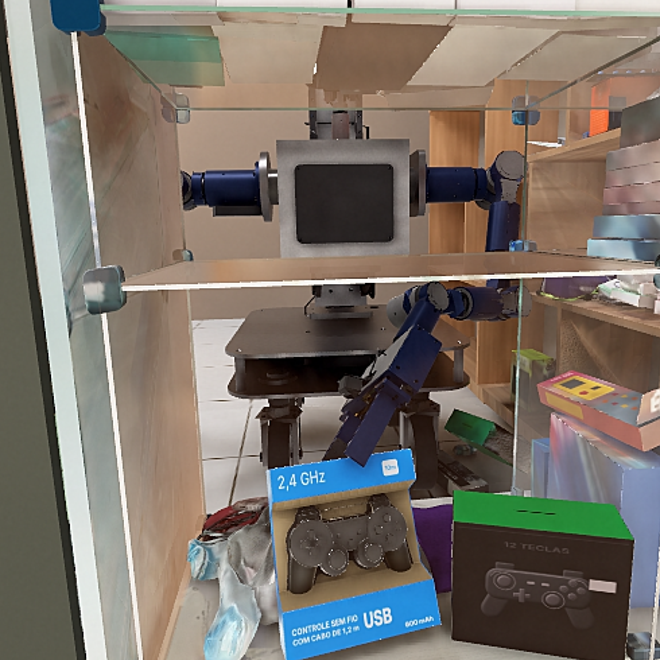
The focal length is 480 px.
point 12,606 camera depth: 42.7 centimetres
point 22,424 camera depth: 39.4 centimetres
point 18,402 camera depth: 39.0 centimetres
point 6,226 camera depth: 36.1 centimetres
point 16,317 camera depth: 37.6 centimetres
point 0,201 camera depth: 35.7 centimetres
